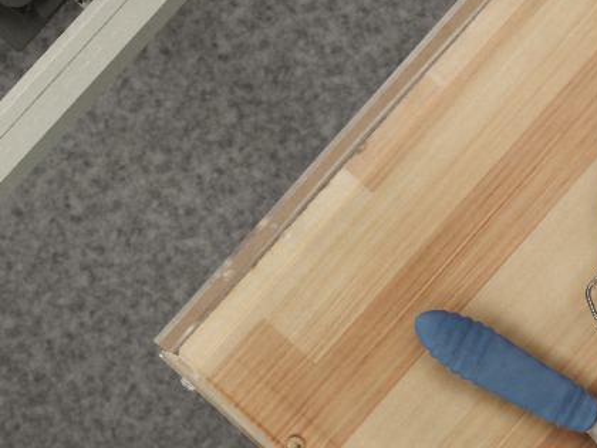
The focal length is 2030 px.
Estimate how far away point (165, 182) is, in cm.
148.7
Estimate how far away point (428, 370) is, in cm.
84.2
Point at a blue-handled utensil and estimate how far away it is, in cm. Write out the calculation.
Location: (532, 391)
Edges: (541, 417), (564, 375)
Size in the image = √((564 - 541)² + (417 - 375)²) = 48 px
True size ≈ 1.9 cm
Depth = focal length · true size / size in the image = 2030 · 1.9 / 48 = 80.4 cm
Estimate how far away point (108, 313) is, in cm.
146.7
